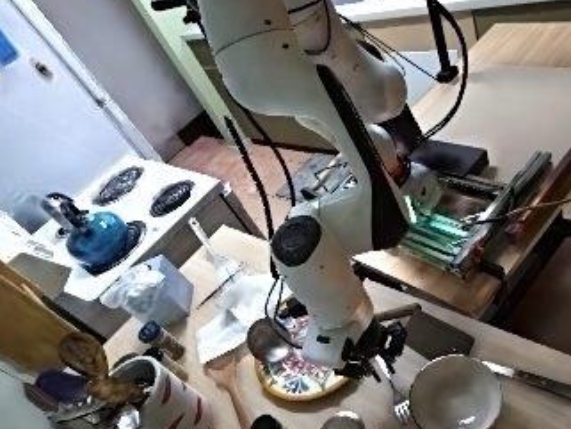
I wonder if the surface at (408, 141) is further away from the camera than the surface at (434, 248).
yes
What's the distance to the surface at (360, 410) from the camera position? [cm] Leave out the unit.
74
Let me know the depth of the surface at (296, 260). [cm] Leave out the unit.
52
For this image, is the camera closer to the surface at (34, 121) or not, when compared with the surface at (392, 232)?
no
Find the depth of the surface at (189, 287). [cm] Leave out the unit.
122
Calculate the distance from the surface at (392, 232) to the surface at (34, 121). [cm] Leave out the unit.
187
